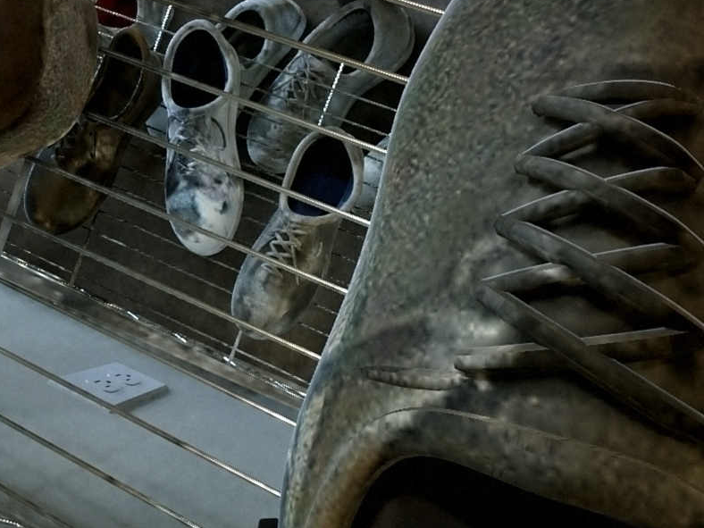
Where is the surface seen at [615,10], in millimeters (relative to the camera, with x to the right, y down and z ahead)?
(50, -49, 115)

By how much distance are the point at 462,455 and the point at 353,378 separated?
0.036 metres

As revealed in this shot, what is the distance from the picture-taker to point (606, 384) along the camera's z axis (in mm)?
82

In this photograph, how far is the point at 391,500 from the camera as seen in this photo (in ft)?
0.509

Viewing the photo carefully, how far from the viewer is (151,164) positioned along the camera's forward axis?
2.897 feet

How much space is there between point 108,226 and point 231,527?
0.599m

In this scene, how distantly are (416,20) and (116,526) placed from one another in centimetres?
72.4

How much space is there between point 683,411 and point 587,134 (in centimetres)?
4.6

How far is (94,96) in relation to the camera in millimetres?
688

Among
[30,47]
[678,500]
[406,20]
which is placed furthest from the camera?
[406,20]

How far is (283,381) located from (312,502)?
0.723 m

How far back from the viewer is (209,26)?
2.011ft

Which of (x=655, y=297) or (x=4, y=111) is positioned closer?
(x=655, y=297)

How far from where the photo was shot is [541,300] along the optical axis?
9.8 cm

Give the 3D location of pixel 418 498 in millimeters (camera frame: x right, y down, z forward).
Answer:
(17, 61, 154)

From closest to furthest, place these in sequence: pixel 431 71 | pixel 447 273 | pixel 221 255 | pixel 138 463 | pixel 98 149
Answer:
pixel 447 273
pixel 431 71
pixel 138 463
pixel 98 149
pixel 221 255

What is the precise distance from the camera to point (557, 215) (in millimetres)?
99

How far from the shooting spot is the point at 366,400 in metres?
0.118

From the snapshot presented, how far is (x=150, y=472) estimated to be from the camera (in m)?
0.470

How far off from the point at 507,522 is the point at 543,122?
97mm

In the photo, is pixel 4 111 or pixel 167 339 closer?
pixel 4 111

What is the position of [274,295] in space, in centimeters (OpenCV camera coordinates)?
(-8.4, 3.4, 62.3)

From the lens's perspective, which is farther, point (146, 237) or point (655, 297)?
point (146, 237)
